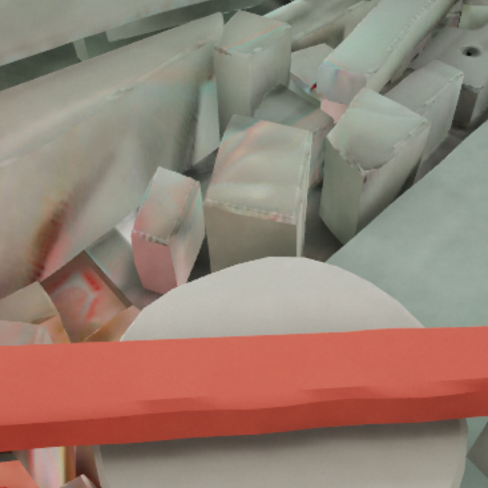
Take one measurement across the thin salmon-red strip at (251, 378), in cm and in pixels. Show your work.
True span ≈ 1.9 cm
Edges: (250, 336), (254, 434)
Apparent span = √((254 − 250)² + (434 − 336)²) = 98 px
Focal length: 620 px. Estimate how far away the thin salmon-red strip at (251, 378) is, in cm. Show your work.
Depth = focal length × true span ÷ apparent span = 620 × 1.9 ÷ 98 = 12.0 cm
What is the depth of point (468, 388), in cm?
10.9
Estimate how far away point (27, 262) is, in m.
0.18
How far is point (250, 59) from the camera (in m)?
0.20
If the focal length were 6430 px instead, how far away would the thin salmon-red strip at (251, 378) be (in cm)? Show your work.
Depth = focal length × true span ÷ apparent span = 6430 × 1.9 ÷ 98 = 124.7 cm
